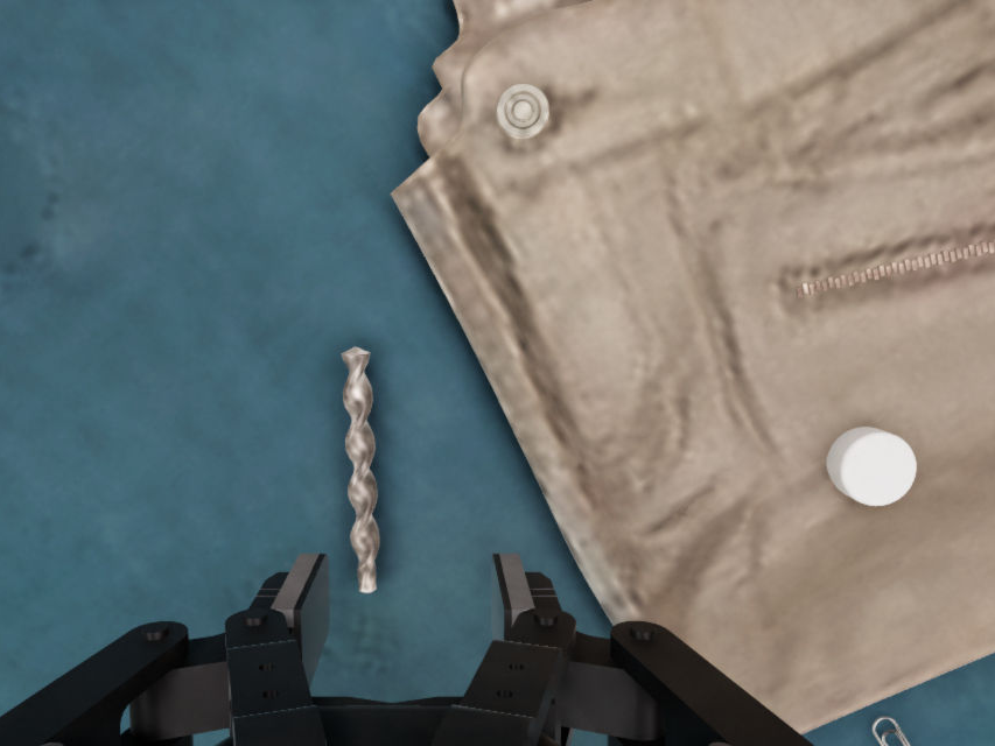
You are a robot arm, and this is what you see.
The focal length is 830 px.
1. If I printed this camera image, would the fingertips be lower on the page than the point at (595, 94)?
yes
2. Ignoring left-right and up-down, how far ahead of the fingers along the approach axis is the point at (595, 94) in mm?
41 mm
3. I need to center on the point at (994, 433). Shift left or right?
right
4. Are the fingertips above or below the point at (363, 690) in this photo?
above
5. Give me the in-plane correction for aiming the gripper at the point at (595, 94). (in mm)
right by 51 mm and up by 130 mm
